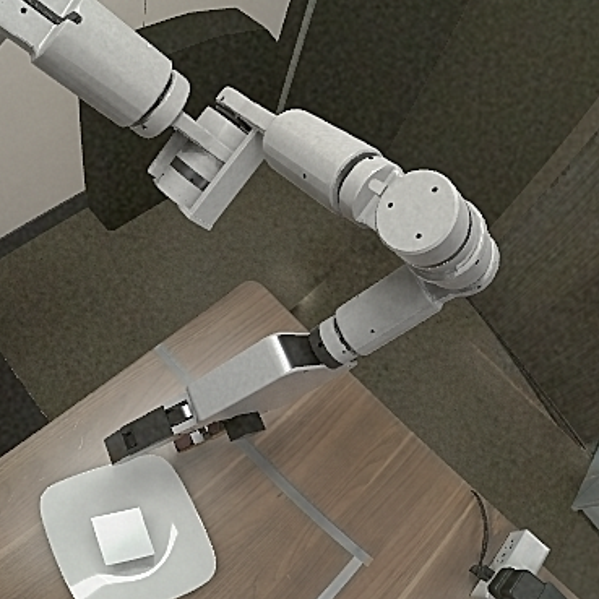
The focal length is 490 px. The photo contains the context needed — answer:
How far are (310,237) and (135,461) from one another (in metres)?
1.526

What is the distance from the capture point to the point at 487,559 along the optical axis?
28.83 inches

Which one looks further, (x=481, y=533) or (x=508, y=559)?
(x=481, y=533)

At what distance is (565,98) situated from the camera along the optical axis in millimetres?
1301

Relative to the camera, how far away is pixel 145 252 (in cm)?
181.5

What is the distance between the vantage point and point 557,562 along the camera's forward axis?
1.634 m

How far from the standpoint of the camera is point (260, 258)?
194.9 centimetres

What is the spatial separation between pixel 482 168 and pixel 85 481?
5.260 ft

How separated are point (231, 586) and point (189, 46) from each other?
139.6 cm

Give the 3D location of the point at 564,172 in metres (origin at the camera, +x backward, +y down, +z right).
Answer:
(-1.513, -0.410, 0.933)

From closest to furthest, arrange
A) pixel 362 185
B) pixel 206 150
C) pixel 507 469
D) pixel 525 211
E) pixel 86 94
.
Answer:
pixel 362 185
pixel 86 94
pixel 206 150
pixel 525 211
pixel 507 469

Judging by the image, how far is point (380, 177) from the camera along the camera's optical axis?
1.365 ft

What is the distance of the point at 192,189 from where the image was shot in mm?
554

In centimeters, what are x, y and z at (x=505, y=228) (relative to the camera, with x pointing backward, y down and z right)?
(-177.8, -25.5, 79.9)

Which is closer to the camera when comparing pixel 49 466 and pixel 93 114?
pixel 49 466

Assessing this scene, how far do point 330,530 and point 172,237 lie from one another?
4.681ft

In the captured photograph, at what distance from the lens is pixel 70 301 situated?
1.635 m
